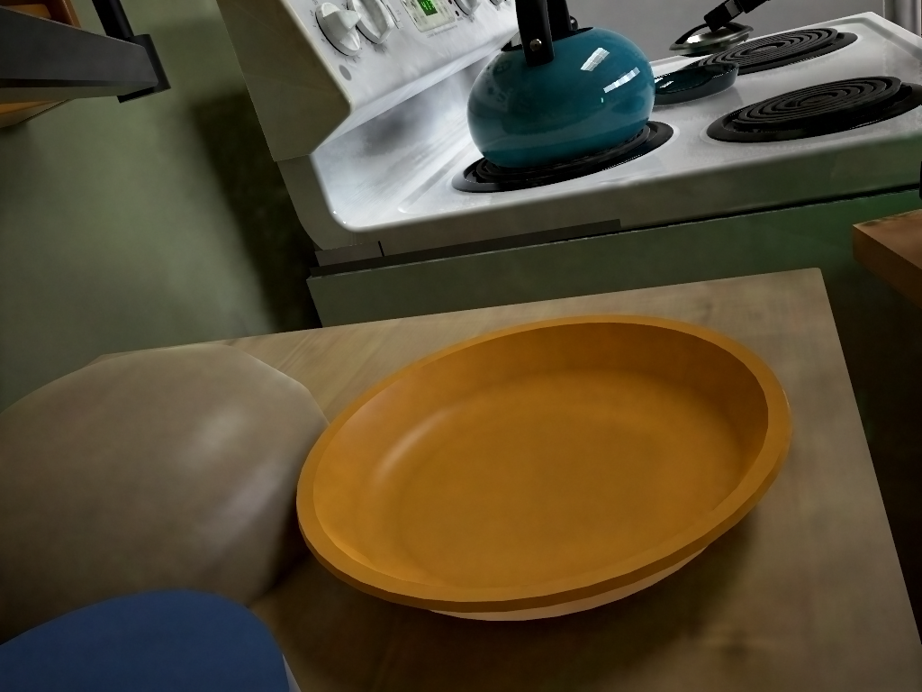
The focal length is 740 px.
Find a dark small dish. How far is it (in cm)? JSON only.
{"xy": [676, 87], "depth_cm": 98.8}
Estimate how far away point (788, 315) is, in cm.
36.9
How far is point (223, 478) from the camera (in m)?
0.278
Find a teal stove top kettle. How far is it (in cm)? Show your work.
Location: (573, 82)
Edge pixels: (489, 62), (635, 134)
Apparent span = sqrt((635 - 489)^2 + (134 - 62)^2) = 163 px
True span: about 16.5 cm
Depth = focal length * true span / apparent span = 740 * 16.5 / 163 = 74.9 cm
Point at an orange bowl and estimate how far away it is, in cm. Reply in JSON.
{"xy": [472, 509], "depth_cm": 28.6}
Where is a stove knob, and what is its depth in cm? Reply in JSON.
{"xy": [338, 22], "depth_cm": 67.7}
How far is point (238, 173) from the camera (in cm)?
79.0
